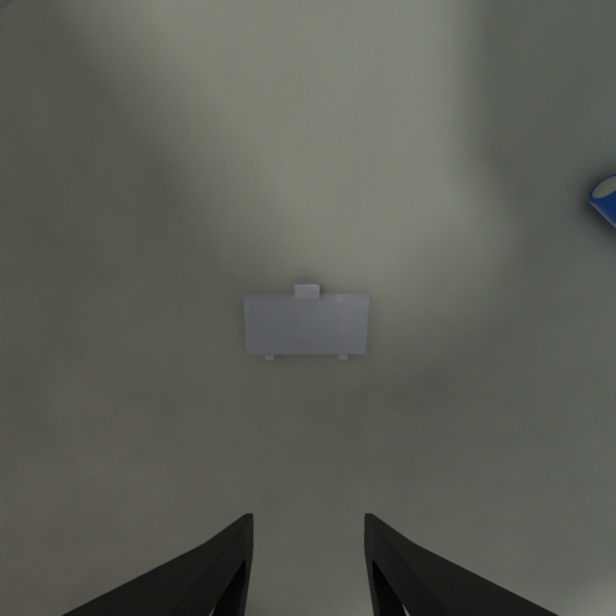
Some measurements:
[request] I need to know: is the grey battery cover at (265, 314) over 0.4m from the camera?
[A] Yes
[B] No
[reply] B
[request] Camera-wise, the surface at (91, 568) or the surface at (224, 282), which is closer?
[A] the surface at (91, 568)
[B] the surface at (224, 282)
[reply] B
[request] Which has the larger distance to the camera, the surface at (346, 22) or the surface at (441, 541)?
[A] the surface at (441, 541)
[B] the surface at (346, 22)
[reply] A
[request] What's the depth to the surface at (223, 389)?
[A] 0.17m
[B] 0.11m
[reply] A
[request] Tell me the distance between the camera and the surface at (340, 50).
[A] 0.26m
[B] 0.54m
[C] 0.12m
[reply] C
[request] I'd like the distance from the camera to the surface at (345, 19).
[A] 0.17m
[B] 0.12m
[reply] B
